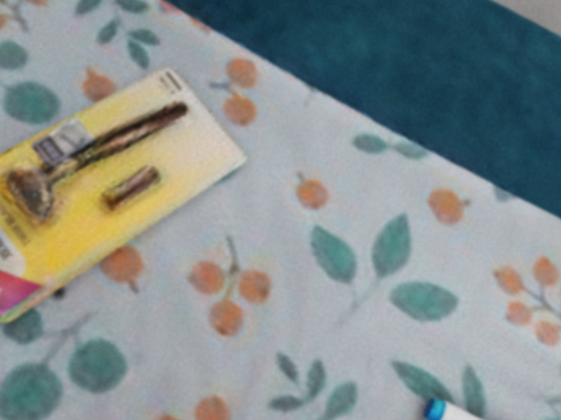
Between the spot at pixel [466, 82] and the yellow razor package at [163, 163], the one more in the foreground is the yellow razor package at [163, 163].
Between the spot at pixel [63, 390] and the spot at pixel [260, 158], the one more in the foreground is the spot at pixel [63, 390].
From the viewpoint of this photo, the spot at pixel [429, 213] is 46.9 centimetres away.
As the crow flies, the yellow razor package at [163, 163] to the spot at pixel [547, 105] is 30.8 centimetres.
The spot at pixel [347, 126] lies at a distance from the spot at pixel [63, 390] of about 25.9 centimetres.
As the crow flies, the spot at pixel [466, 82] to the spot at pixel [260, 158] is 18.4 centimetres.
